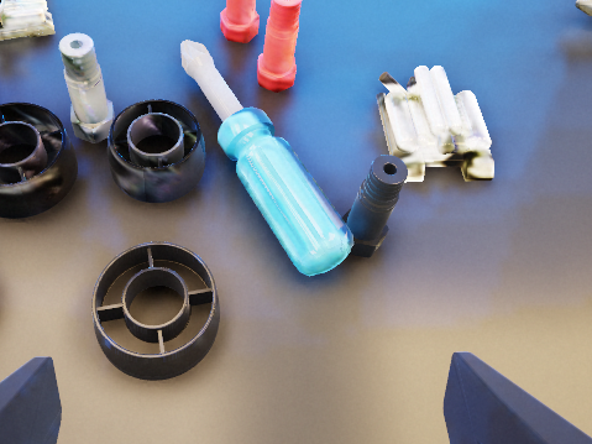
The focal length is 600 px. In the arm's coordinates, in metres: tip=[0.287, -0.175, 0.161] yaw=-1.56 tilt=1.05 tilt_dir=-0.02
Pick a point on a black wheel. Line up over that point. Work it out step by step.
Black wheel: pixel (186, 272)
Spot straight below the gripper: below the image
Error right in the image ≈ -0.018 m
Error up in the image ≈ 0.070 m
Image right, in the arm's axes = (cos(yaw), sin(yaw)) = (cos(-1.56), sin(-1.56)) = (0.011, -1.000)
Image up, in the arm's axes = (-sin(yaw), cos(yaw)) = (1.000, 0.011)
Move = error right × image right + error up × image up = -0.018 × (0.011, -1.000) + 0.070 × (1.000, 0.011) = (0.070, 0.019) m
New position = tip + move = (0.287, -0.175) + (0.070, 0.019) = (0.357, -0.156) m
Length of the move = √(0.070² + 0.019²) = 0.073 m
Lined up before the move (within 0.02 m)? 0.073 ≥ 0.02, so no
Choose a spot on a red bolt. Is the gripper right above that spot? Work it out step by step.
Red bolt: pixel (277, 53)
Spot straight below the gripper: below the image
Error right in the image ≈ 0.019 m
Error up in the image ≈ 0.178 m
Image right, in the arm's axes = (cos(yaw), sin(yaw)) = (cos(-1.56), sin(-1.56)) = (0.011, -1.000)
Image up, in the arm's axes = (-sin(yaw), cos(yaw)) = (1.000, 0.011)
Move = error right × image right + error up × image up = 0.019 × (0.011, -1.000) + 0.178 × (1.000, 0.011) = (0.178, -0.017) m
New position = tip + move = (0.287, -0.175) + (0.178, -0.017) = (0.465, -0.192) m
Length of the move = √(0.178² + (-0.017)²) = 0.179 m
Lined up (within 0.02 m)? 0.179 ≥ 0.02, so no
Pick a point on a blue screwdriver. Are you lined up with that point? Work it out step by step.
Blue screwdriver: pixel (310, 226)
Spot straight below the gripper: below the image
Error right in the image ≈ 0.030 m
Error up in the image ≈ 0.084 m
Image right, in the arm's axes = (cos(yaw), sin(yaw)) = (cos(-1.56), sin(-1.56)) = (0.011, -1.000)
Image up, in the arm's axes = (-sin(yaw), cos(yaw)) = (1.000, 0.011)
Move = error right × image right + error up × image up = 0.030 × (0.011, -1.000) + 0.084 × (1.000, 0.011) = (0.084, -0.029) m
New position = tip + move = (0.287, -0.175) + (0.084, -0.029) = (0.371, -0.204) m
Length of the move = √(0.084² + (-0.029)²) = 0.089 m
Lined up (within 0.02 m)? 0.089 ≥ 0.02, so no
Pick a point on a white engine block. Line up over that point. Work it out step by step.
White engine block: pixel (8, 16)
Spot straight below the gripper: below the image
Error right in the image ≈ -0.116 m
Error up in the image ≈ 0.208 m
Image right, in the arm's axes = (cos(yaw), sin(yaw)) = (cos(-1.56), sin(-1.56)) = (0.011, -1.000)
Image up, in the arm's axes = (-sin(yaw), cos(yaw)) = (1.000, 0.011)
Move = error right × image right + error up × image up = -0.116 × (0.011, -1.000) + 0.208 × (1.000, 0.011) = (0.207, 0.118) m
New position = tip + move = (0.287, -0.175) + (0.207, 0.118) = (0.494, -0.057) m
Length of the move = √(0.207² + 0.118²) = 0.238 m
Lined up before the move (within 0.02 m)? 0.238 ≥ 0.02, so no
